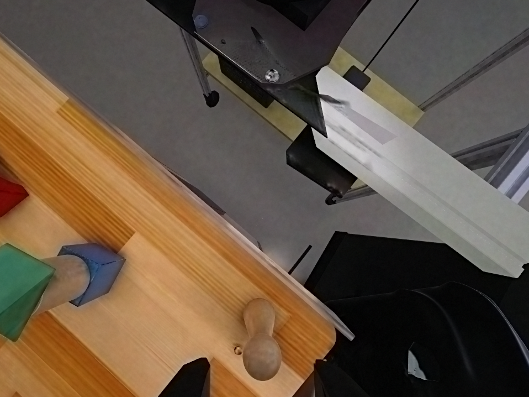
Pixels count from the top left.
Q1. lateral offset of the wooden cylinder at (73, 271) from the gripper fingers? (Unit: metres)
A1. left: 0.110 metres

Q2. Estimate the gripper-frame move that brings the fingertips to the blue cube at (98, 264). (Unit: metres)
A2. left: 0.104 metres, up: 0.045 metres and forward: 0.041 metres

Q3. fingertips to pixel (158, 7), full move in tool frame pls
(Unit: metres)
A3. left: 0.071 metres, up: 0.227 metres and forward: 0.042 metres

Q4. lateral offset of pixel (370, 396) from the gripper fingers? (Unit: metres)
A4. right: 0.128 metres

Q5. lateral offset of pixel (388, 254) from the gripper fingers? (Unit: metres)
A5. right: 0.259 metres

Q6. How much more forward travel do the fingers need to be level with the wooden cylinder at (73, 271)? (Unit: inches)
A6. 1.1 inches

